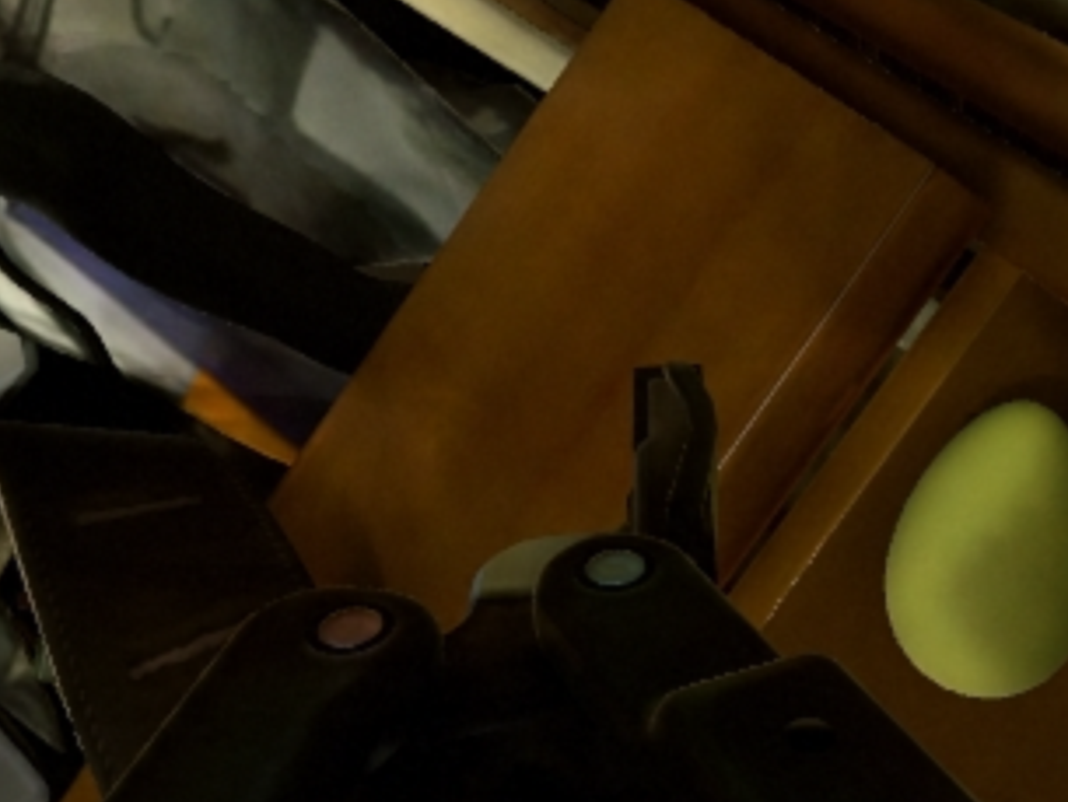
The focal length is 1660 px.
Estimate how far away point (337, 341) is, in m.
0.404
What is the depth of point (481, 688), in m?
0.116
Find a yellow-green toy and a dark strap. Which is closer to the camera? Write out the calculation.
Yellow-green toy: pixel (1034, 541), depth ≈ 27.9 cm
Dark strap: pixel (12, 106), depth ≈ 34.6 cm
Compare the depths: 27.9 < 34.6
Closer: yellow-green toy
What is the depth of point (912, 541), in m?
0.288
